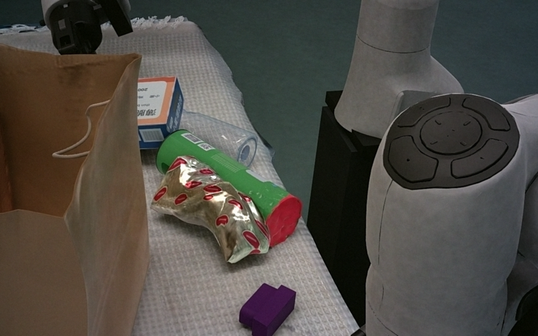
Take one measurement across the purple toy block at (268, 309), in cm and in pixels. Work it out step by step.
Physical size ≈ 4.5 cm
Edges: (252, 295), (283, 321)
Size in the image = √((283 - 252)² + (321 - 295)²) = 40 px
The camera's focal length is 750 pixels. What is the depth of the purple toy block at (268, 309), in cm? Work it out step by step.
Distance from the camera = focal length × physical size / size in the image = 750 × 4.5 / 40 = 84.4 cm
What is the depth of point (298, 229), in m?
0.96
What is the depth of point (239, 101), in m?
1.23
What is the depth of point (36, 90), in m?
0.76
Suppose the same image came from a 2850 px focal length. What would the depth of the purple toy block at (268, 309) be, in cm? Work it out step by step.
Distance from the camera = focal length × physical size / size in the image = 2850 × 4.5 / 40 = 320.6 cm
